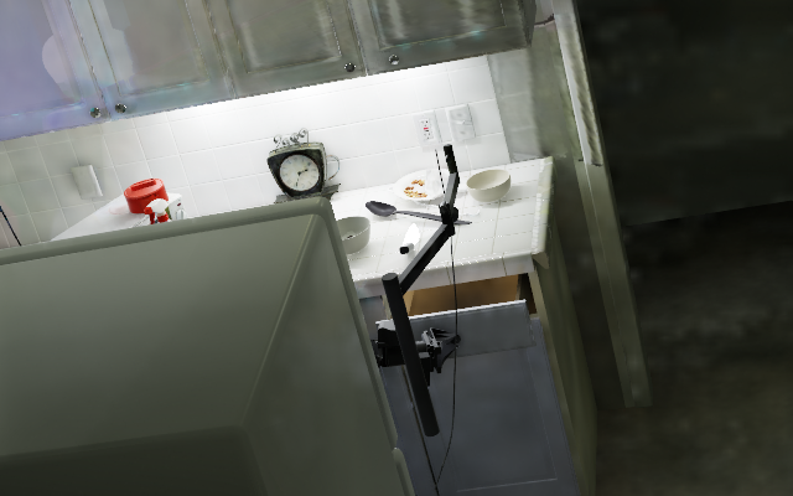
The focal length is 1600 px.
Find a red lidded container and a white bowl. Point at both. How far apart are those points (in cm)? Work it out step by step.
Red lidded container: at (145, 186), depth ≈ 472.7 cm
White bowl: at (497, 181), depth ≈ 474.7 cm
Difference in the image plane ≈ 104.1 cm
Depth difference = 474.7 − 472.7 = 2.0 cm
Straight-line distance = √(difference in the image plane² + depth difference²) = √(104.1² + 2.0²) = 104.1 cm
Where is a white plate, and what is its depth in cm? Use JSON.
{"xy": [410, 184], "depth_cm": 488.6}
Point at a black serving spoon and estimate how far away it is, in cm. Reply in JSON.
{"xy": [388, 208], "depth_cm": 478.1}
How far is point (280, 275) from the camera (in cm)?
260.6
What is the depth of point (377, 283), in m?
4.417
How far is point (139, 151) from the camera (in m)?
5.027
